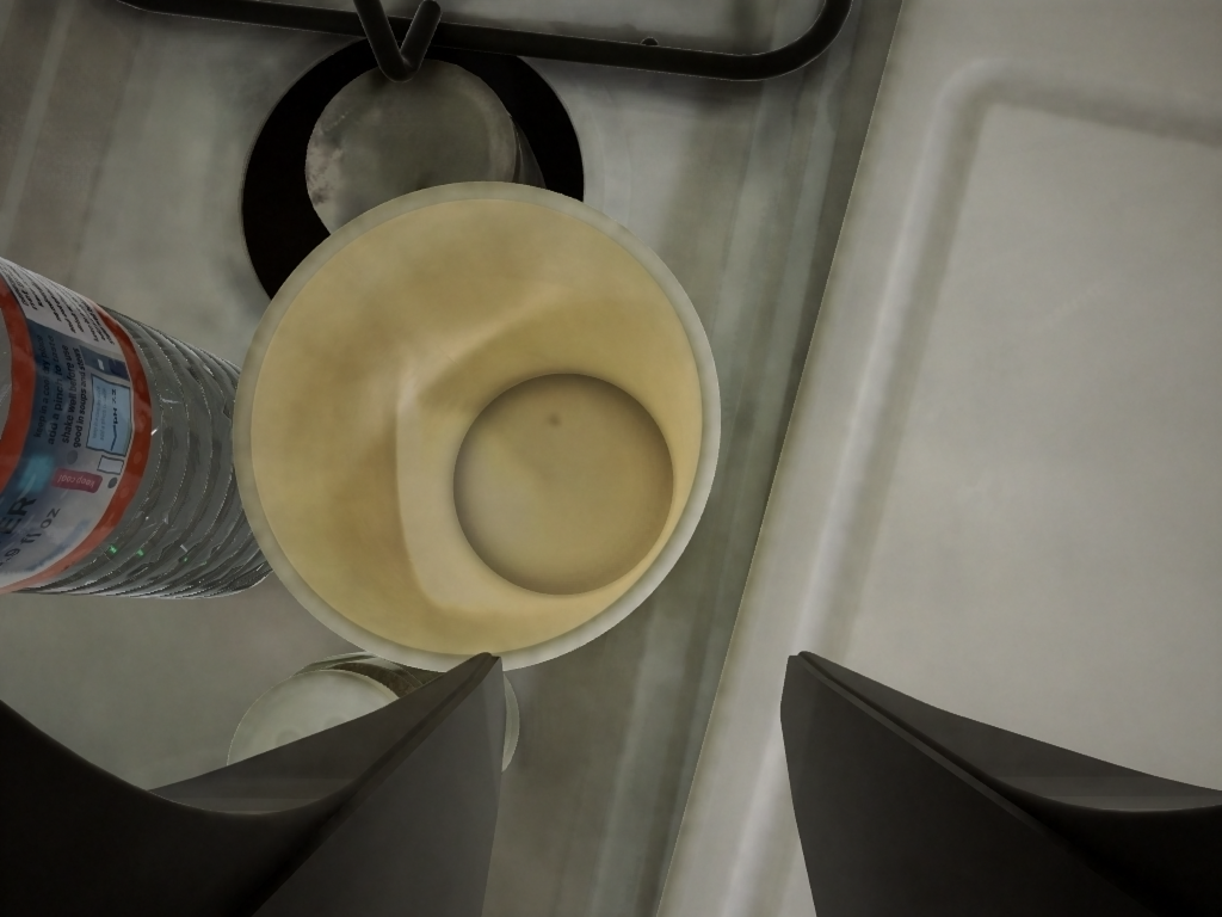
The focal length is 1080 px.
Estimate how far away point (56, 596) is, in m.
0.312
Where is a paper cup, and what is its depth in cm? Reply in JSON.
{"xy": [420, 498], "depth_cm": 27.1}
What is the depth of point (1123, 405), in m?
0.221
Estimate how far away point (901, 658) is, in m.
0.220
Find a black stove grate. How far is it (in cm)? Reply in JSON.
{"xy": [288, 17], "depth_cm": 31.2}
